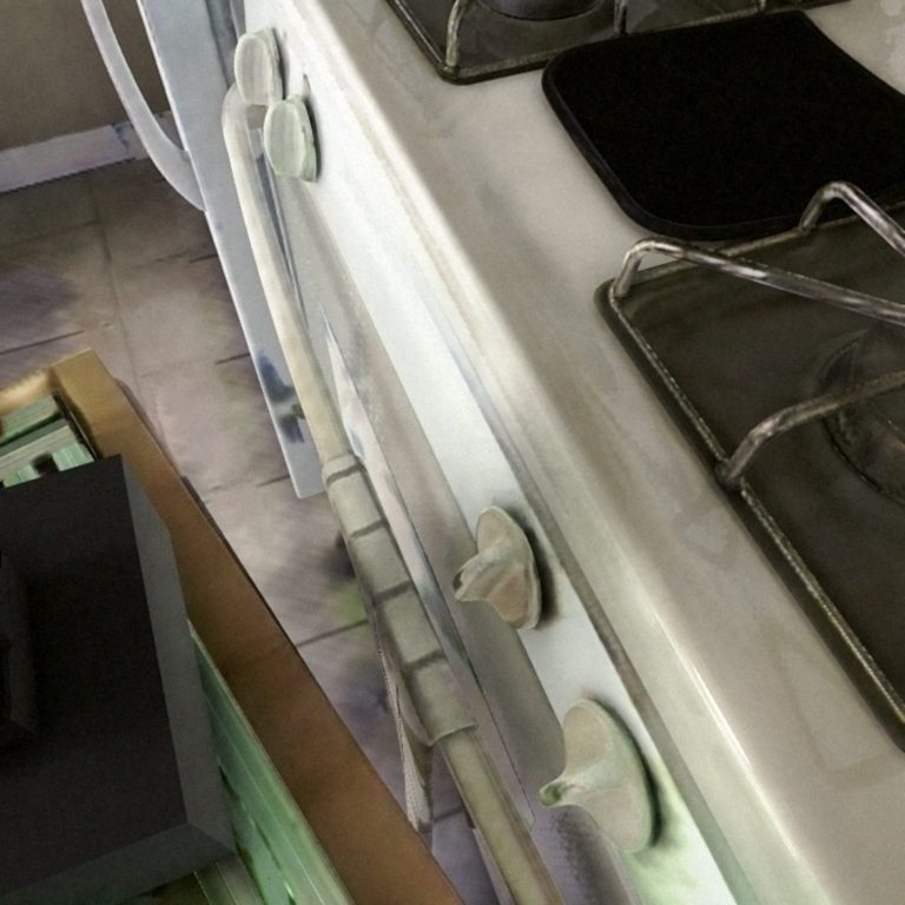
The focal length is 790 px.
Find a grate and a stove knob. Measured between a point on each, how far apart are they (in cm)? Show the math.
Grate: at (450, 65), depth ≈ 43.8 cm
Stove knob: at (251, 58), depth ≈ 55.5 cm
Difference across the image ≈ 15.4 cm
Depth difference = 55.5 - 43.8 = 11.7 cm
Straight-line distance = √(difference across the image² + depth difference²) = √(15.4² + 11.7²) = 19.3 cm
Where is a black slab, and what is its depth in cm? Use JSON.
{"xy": [680, 145], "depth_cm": 39.8}
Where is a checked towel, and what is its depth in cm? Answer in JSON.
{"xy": [423, 673], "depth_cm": 37.6}
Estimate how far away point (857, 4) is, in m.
0.492
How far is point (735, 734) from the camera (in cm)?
22.9
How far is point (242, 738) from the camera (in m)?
0.307
